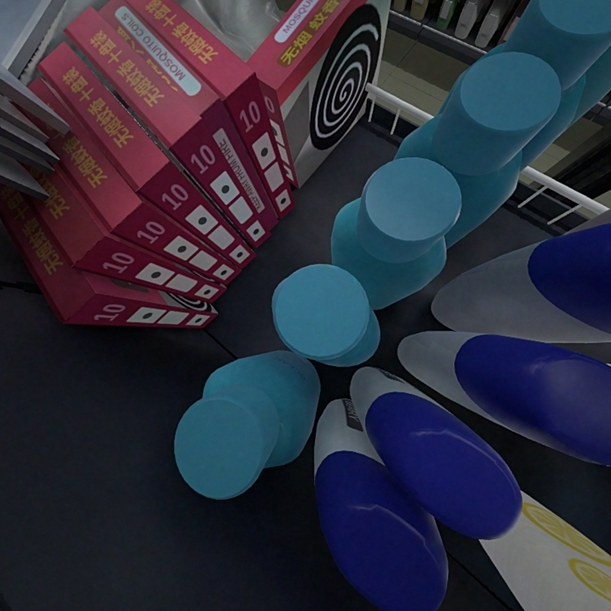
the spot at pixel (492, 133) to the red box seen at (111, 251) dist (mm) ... 189
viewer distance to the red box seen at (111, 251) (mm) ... 130
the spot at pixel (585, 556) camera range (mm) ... 118
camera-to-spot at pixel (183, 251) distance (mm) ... 175
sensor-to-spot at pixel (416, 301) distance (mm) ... 232
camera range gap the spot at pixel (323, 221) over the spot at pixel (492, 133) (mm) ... 179
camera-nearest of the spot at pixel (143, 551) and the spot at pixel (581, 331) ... spot at pixel (143, 551)
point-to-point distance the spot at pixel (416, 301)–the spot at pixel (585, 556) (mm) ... 183
